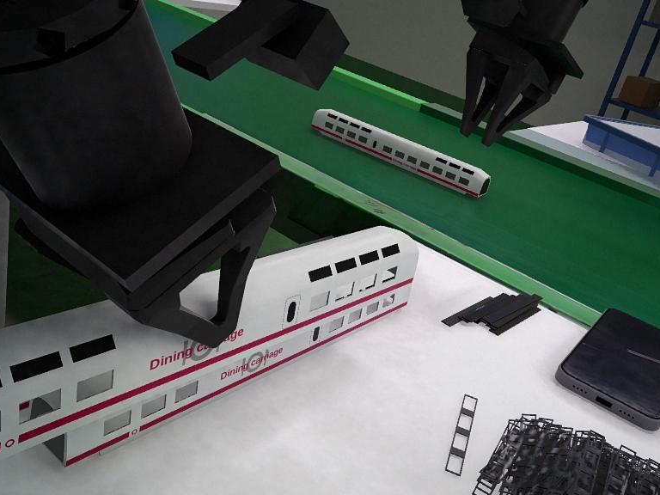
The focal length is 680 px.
Determine the additional camera distance of the black strip located at (501, 313) over point (23, 468). Give it in centimetres. -> Just about 25.6 cm.
Determine the additional camera distance of point (498, 435) over the white train shell located at (106, 333). Give it in centimetres. -> Just about 17.1 cm.
Determine the additional camera distance of point (374, 342) over point (155, 295). Give it in centimetres. -> Just about 27.1 cm.
Determine the additional camera distance of point (465, 345) over point (273, 312). Give it in centimetres. -> Just about 19.4 cm.
So how far is point (23, 468) from the black strip located at (501, 313) (centimetres)? -> They're about 39.1 cm apart.
What is the true 3D distance from the black smartphone located at (619, 364) to the white train shell located at (106, 333) (centimetres)? -> The distance is about 41.8 cm.
